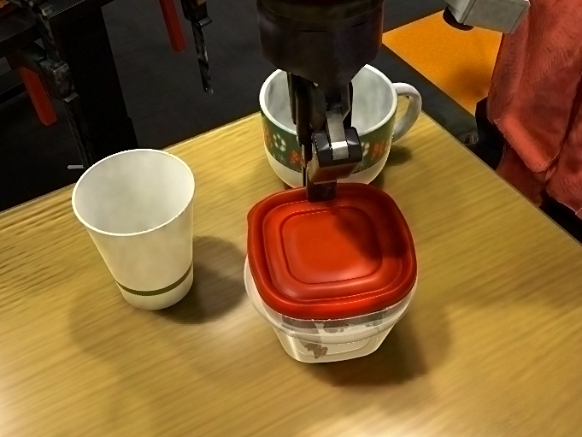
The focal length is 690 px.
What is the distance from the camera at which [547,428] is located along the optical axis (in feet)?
1.60

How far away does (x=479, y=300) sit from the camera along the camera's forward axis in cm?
56.3

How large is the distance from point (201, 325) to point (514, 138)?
0.60m

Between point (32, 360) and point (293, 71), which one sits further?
point (32, 360)

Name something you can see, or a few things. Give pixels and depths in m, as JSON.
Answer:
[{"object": "red lid", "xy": [308, 242], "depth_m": 0.488}, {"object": "white cup", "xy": [158, 186], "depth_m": 0.554}]

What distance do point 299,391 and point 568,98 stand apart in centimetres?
60.6

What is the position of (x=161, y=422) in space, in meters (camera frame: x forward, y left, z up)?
(0.495, 0.093, -0.145)

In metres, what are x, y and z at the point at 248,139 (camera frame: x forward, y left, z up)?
(0.702, 0.043, 0.080)

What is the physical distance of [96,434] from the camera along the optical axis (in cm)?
48.9

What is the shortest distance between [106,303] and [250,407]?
15.3 cm

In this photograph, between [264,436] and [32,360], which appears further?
[32,360]

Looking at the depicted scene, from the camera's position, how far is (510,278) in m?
0.58

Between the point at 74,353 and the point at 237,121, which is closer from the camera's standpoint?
the point at 74,353

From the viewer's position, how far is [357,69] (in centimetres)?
40.3

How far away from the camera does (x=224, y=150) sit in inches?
27.22

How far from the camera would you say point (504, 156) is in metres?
1.04

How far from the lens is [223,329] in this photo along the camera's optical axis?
54.8 cm

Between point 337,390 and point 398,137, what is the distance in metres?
0.27
